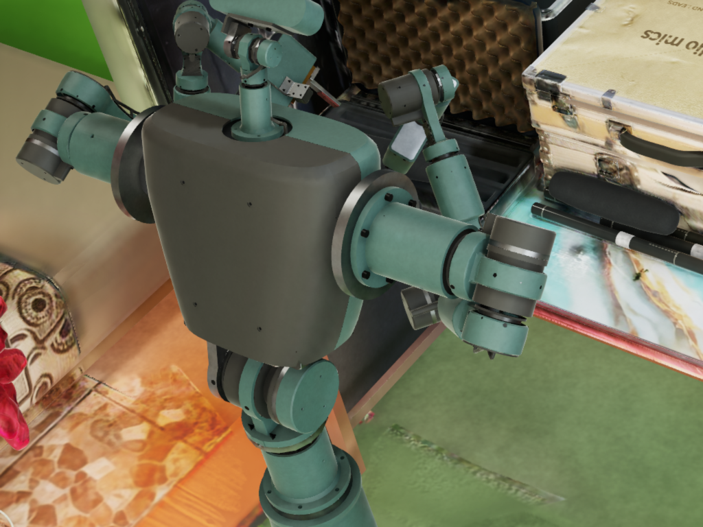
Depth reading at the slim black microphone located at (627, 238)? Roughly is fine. Around 2.3 m.
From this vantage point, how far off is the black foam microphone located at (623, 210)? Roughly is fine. Estimated at 2.3 m.
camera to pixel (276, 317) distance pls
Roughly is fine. Its depth is about 1.9 m.
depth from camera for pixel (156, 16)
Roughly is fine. Approximately 2.4 m.
